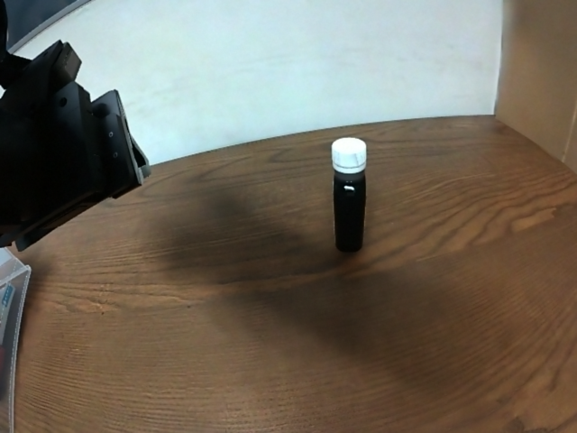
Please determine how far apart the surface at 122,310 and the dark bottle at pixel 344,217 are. 25.9 centimetres
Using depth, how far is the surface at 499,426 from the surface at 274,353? 19.9 centimetres
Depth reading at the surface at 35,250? 36.9 centimetres
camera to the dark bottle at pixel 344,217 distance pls 24.7 centimetres
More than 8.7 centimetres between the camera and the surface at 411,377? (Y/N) Y
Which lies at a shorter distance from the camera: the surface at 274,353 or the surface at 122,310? The surface at 274,353
